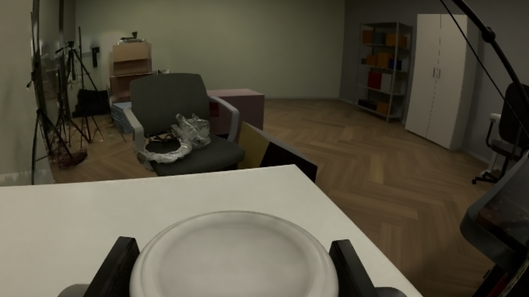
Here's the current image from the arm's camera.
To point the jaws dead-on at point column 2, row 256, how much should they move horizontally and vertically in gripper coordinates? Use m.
Left: 0.288m, down: 0.113m
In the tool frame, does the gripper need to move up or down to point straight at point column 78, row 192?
Down
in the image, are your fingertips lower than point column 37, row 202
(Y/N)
Y
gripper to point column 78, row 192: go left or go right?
Left
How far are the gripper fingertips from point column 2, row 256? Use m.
About 0.313m
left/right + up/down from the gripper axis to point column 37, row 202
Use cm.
Left: 32.1cm, down: 10.9cm
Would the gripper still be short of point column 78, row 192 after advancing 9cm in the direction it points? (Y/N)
Y
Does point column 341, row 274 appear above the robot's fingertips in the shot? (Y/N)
N
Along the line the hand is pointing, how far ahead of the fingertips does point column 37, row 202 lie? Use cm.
About 17.2cm
